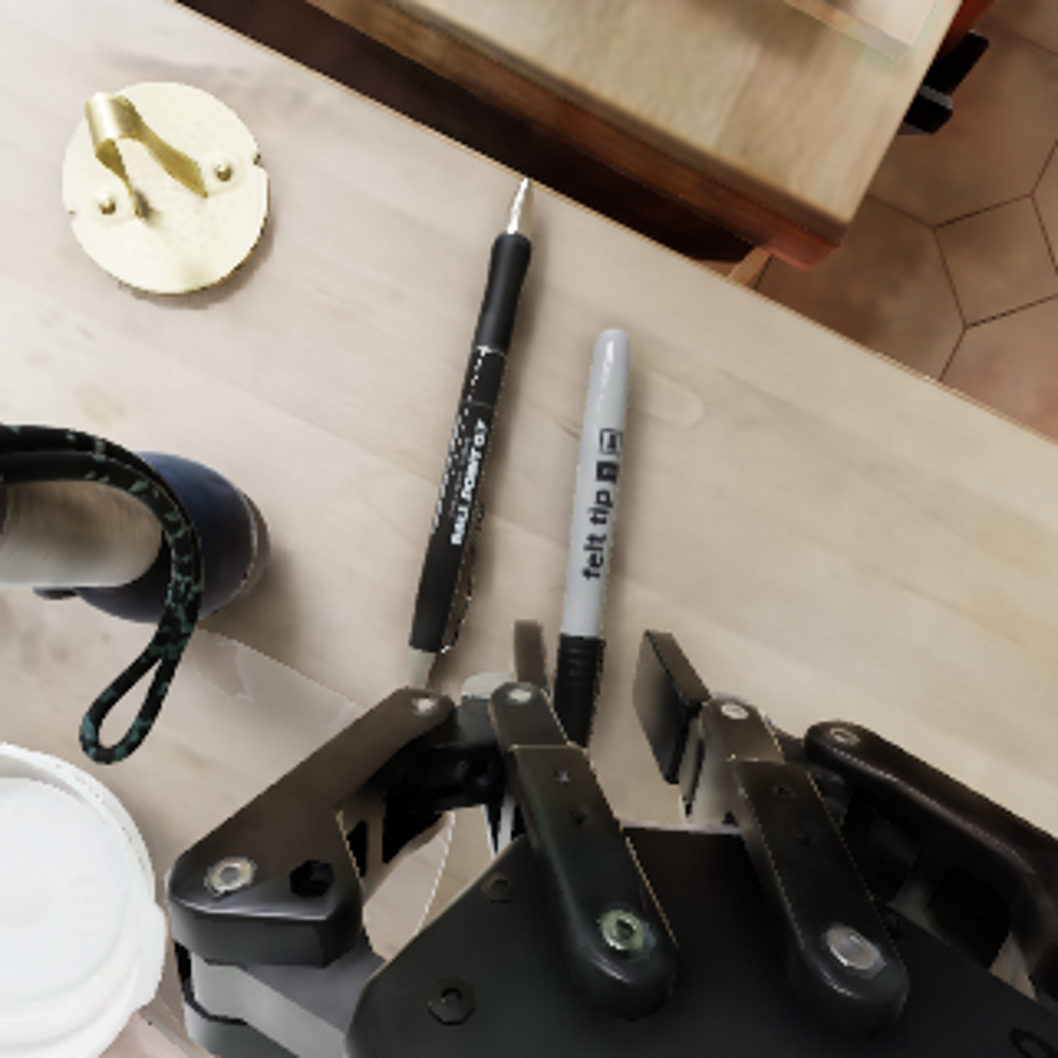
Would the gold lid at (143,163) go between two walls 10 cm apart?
Yes.
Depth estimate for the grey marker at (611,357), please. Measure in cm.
Looks like 17.3 cm.
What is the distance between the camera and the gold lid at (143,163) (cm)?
The depth is 17.8 cm.
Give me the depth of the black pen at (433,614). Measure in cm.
Somewhere near 17.3 cm.
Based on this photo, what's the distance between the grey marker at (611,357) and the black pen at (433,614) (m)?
Somewhere around 0.086 m.
